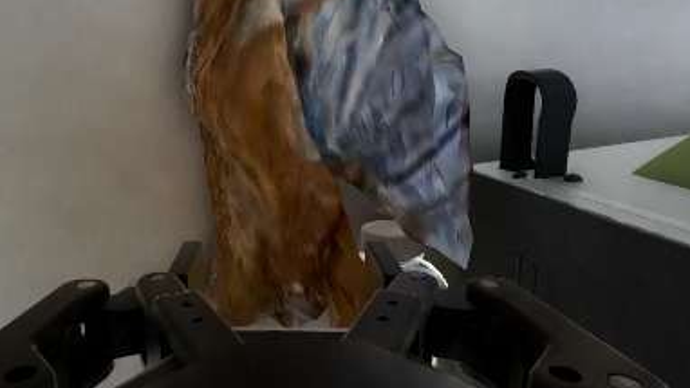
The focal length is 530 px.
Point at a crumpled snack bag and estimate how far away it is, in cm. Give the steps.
Position in the image: (345, 55)
Edges: (200, 135), (469, 135)
Size in pixels = 469 - 200 = 269 px
True size ≈ 10.3 cm
Distance from the camera = focal length × true size / size in pixels = 530 × 10.3 / 269 = 20.3 cm
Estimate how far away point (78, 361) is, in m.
0.15
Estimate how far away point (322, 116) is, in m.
0.20
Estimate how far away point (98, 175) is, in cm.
22.4
